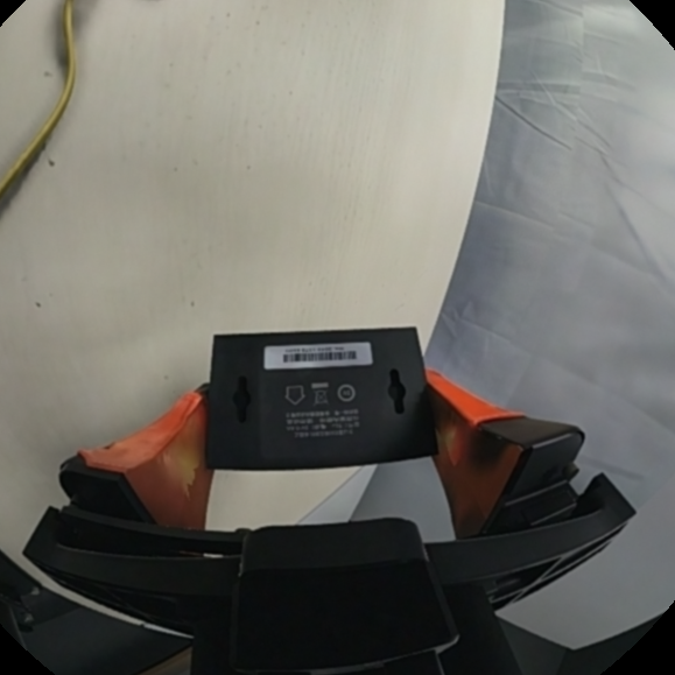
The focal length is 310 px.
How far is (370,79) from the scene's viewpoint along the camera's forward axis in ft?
0.553

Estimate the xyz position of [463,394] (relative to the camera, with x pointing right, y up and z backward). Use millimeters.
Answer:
(44, -20, -99)

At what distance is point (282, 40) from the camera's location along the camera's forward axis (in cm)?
10.9

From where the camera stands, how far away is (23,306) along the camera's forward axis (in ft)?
0.269

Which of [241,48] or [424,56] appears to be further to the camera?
[424,56]

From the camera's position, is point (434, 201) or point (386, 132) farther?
point (434, 201)

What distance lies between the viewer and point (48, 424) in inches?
4.27

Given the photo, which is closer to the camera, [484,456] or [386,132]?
[484,456]

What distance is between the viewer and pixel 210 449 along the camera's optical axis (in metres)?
0.095

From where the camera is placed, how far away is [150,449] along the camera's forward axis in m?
0.066

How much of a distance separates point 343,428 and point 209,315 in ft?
0.376

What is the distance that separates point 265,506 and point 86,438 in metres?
0.298

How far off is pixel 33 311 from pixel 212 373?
0.094 meters

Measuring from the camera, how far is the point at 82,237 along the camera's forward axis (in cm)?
9.4

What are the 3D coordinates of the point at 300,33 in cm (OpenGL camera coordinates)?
(-2.0, 17.5, -11.2)

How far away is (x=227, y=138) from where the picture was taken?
0.410 feet

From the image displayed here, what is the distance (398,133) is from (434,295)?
1.009 ft
